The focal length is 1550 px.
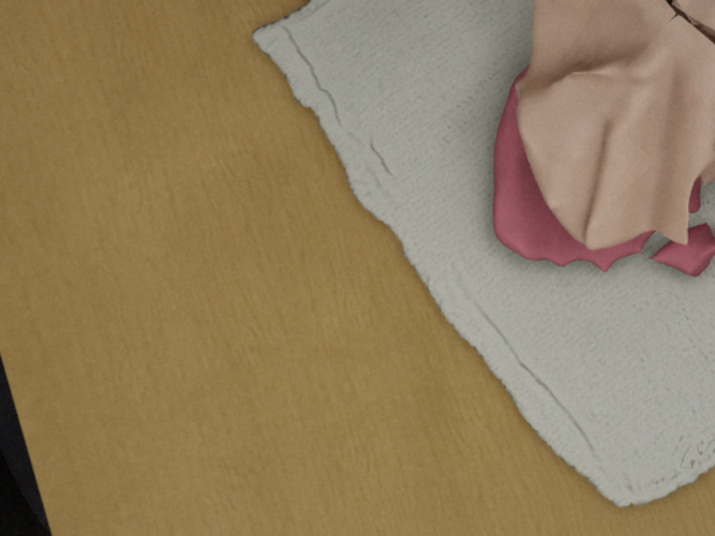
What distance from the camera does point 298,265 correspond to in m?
1.056

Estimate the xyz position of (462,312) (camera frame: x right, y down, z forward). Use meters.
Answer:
(0.070, 0.030, 1.035)

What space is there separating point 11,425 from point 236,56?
1.453ft

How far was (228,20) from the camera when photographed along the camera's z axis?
1.083m

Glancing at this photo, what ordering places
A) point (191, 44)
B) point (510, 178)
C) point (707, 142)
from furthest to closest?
point (191, 44) → point (510, 178) → point (707, 142)

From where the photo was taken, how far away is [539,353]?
1.026 m

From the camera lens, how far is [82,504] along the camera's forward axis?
3.453 feet

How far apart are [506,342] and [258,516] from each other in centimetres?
20.3

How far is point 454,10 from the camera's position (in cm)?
106.1

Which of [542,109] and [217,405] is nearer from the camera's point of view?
[542,109]

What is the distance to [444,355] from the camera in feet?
3.405

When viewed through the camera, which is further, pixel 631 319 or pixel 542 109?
pixel 631 319

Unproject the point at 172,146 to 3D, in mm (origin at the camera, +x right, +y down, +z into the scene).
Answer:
(-128, -84, 1076)

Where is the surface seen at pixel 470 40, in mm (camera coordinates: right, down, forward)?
(77, -155, 1057)

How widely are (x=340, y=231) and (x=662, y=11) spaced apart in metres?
0.279

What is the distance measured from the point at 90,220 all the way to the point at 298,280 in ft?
0.499

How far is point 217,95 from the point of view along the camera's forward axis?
3.533ft

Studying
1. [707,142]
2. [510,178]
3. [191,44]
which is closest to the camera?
[707,142]

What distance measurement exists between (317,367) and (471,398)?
0.348 ft

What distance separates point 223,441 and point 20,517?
1.111 meters

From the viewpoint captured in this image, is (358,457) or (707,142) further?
(358,457)

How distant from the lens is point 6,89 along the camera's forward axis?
1094 millimetres

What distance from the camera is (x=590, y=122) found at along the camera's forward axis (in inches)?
36.78
